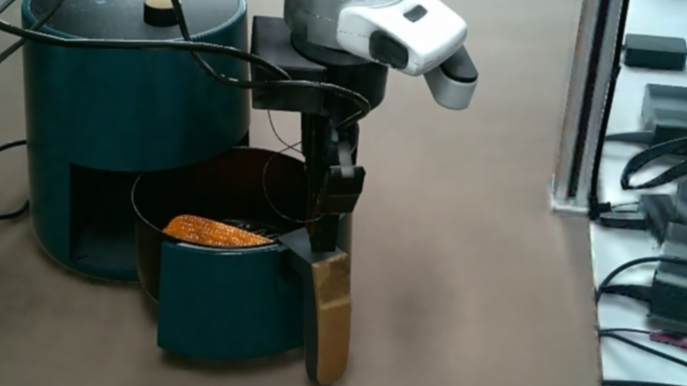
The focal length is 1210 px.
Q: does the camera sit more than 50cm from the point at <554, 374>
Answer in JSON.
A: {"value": true}
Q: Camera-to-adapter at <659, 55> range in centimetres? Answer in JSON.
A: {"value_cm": 171.9}
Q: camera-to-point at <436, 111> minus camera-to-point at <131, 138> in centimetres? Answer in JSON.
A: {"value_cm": 46.9}
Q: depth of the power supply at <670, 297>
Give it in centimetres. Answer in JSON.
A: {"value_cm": 117.0}
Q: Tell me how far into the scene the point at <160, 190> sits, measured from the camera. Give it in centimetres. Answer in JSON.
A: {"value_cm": 115.6}
